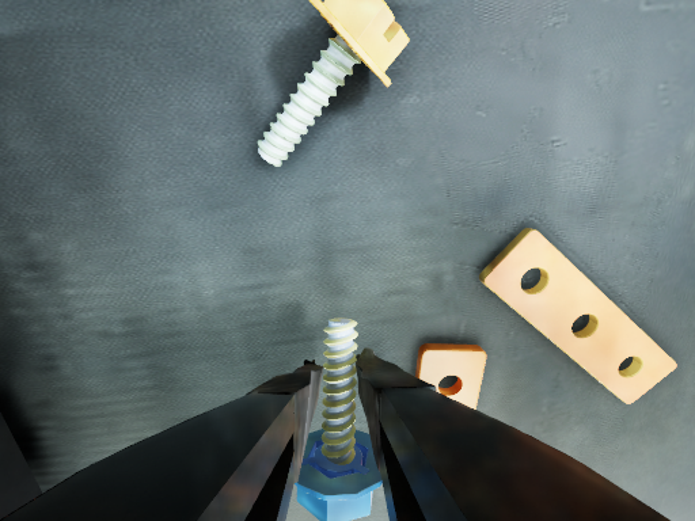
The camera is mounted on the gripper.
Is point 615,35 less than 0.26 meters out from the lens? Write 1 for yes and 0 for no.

1

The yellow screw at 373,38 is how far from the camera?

0.081 meters.

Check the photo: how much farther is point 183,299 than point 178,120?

0.020 meters.

